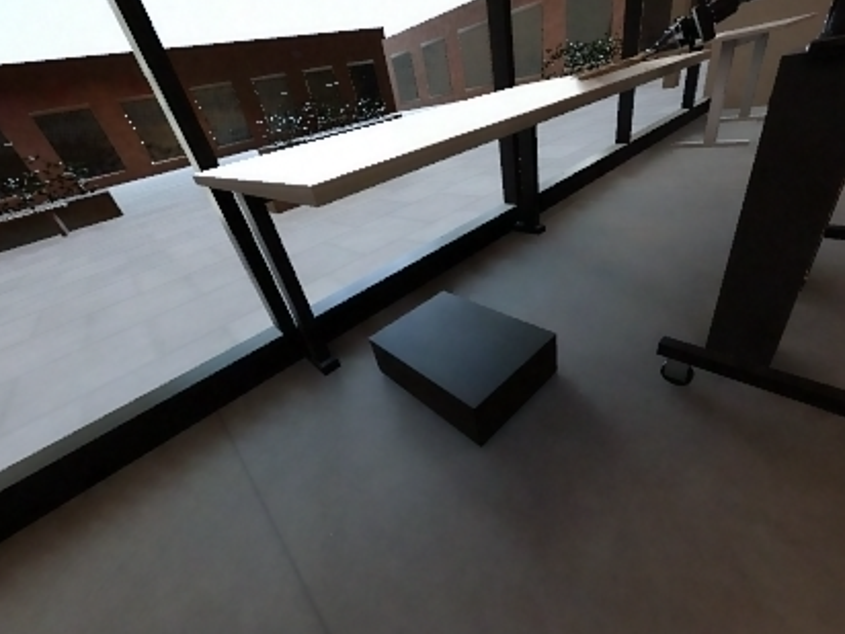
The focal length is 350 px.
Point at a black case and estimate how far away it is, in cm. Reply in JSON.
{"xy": [497, 376], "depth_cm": 93.3}
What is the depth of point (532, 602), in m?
0.644
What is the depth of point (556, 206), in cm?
236.4
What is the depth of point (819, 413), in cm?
83.5
